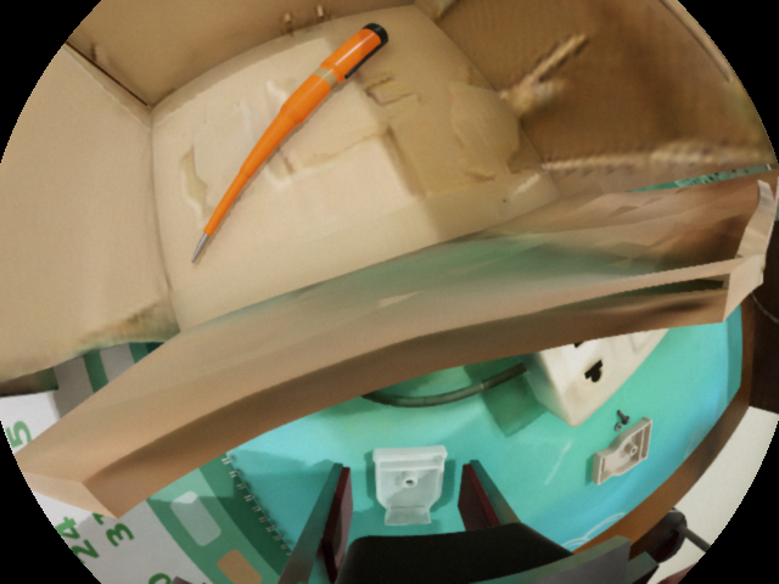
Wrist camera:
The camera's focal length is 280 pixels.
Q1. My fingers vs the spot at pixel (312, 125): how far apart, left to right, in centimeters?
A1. Roughly 4.0 centimeters to the left.

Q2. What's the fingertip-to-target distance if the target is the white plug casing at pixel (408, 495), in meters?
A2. Close to 0.015 meters.

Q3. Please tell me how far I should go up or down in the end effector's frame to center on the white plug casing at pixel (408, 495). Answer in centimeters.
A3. It's 1.1 centimeters down in the gripper's frame.

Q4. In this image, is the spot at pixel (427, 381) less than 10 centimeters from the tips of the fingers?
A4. yep

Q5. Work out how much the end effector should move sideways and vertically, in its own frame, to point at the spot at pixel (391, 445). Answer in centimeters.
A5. Move the gripper 0.6 centimeters to the left and 1.5 centimeters up.

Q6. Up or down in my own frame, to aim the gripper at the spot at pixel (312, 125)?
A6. It's up.

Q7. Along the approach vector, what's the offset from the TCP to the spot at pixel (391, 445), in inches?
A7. Looks like 0.4 inches.

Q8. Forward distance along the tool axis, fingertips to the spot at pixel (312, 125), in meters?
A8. Roughly 0.007 meters.

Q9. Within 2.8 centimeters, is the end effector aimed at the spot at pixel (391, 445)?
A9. yep

